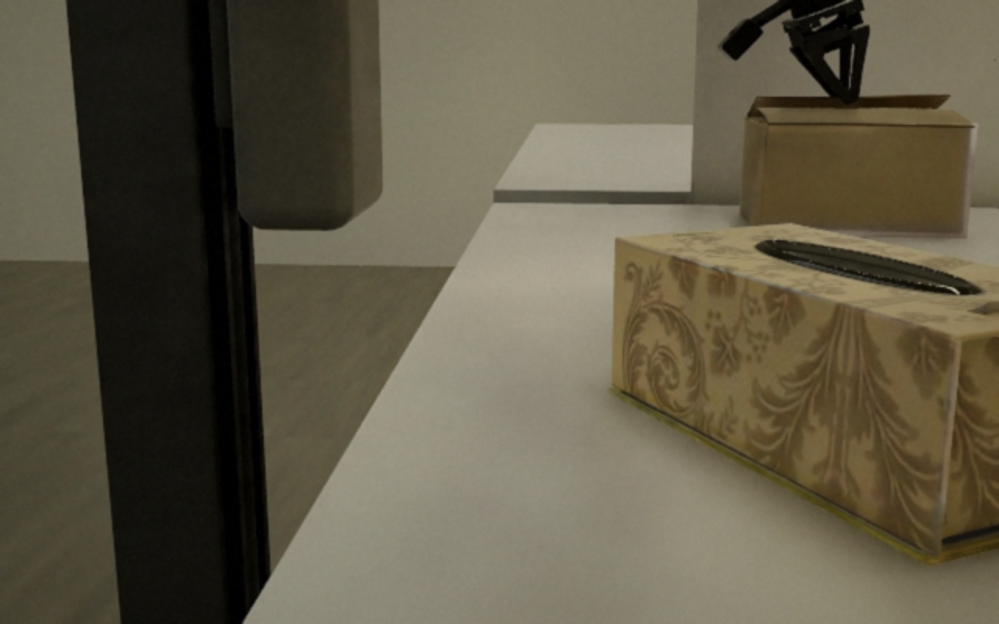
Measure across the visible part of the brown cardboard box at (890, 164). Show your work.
Real size ≈ 23.9 cm
Endpoints: (741, 162), (974, 166)
Apparent size = √((974 − 741)² + (166 − 162)²) = 233 px
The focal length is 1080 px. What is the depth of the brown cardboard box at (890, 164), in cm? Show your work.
Distance = focal length × real size ÷ apparent size = 1080 × 23.9 ÷ 233 = 110.8 cm
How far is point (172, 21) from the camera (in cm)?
84.2
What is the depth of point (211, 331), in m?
0.908
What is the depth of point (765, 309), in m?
0.468
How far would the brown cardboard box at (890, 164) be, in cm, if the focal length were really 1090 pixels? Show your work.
Distance = focal length × real size ÷ apparent size = 1090 × 23.9 ÷ 233 = 111.8 cm
